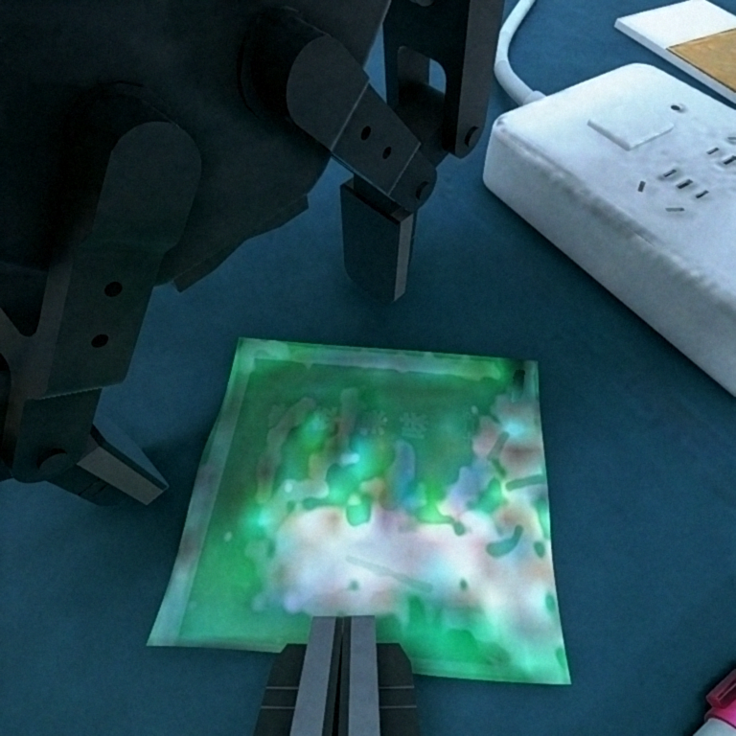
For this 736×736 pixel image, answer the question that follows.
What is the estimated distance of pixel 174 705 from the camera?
0.106 metres

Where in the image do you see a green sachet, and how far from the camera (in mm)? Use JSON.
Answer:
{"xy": [392, 451], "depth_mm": 131}

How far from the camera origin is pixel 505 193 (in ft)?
0.623

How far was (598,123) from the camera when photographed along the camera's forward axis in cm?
17.5

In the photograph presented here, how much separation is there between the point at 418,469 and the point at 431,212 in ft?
0.372

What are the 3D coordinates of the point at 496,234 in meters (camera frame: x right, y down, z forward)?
(0.052, -0.054, 0.187)

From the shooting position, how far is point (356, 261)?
0.498 ft

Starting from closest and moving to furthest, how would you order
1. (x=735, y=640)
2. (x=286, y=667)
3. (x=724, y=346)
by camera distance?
(x=286, y=667) → (x=735, y=640) → (x=724, y=346)

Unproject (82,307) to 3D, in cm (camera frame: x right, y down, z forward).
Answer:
(-3.9, -0.8, 6.3)

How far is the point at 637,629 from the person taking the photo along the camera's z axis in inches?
4.50

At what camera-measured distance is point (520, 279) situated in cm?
17.4

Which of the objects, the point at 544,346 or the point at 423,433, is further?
the point at 544,346

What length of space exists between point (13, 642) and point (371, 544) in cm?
8.9

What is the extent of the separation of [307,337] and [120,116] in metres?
0.109

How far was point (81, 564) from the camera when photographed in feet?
0.398

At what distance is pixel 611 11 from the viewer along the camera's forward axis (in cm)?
29.1

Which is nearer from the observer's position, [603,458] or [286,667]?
[286,667]

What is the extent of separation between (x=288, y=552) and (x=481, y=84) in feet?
0.402
